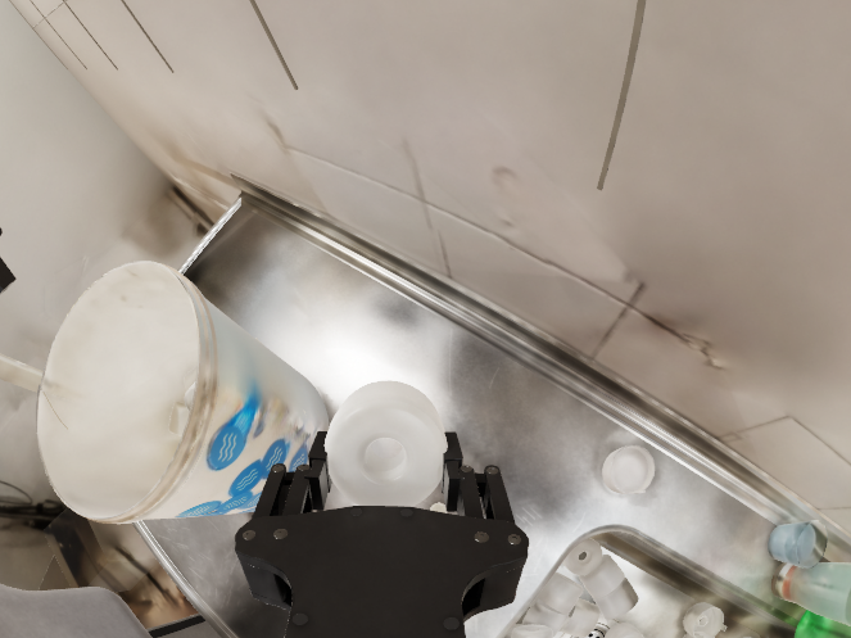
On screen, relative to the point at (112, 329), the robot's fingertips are lower.
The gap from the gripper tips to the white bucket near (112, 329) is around 352 mm.
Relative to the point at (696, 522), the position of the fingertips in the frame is higher.
